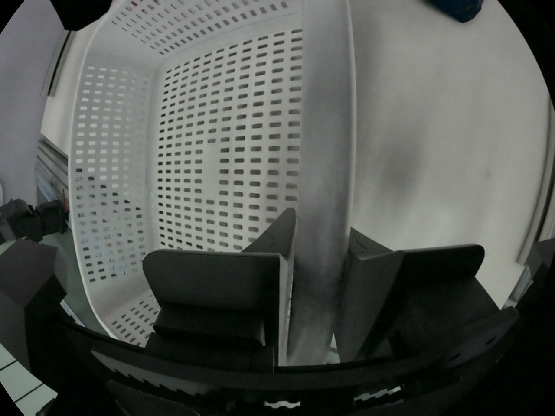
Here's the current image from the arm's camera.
Query: The spot at pixel (200,176) is further than the white plastic basket located at (318,154) by how much in cm? Just the number.
Result: 14.8
Query: Along the viewing direction, how far away is the spot at pixel (115,40) in cm? Just the number.
Result: 15.1
Query: Who's closer to the camera, the spot at pixel (286,113) or the spot at pixel (272,354)?
Result: spot at pixel (272,354)
Query: Work out how much farther the spot at pixel (47,220) lies from the camera than the spot at pixel (501,292) does. Report lengths in cm. Just the number.
Result: 13.6
Query: How far does the spot at pixel (443,109) lie from the point of view of this shot in cm? Just the number.
Result: 16.7
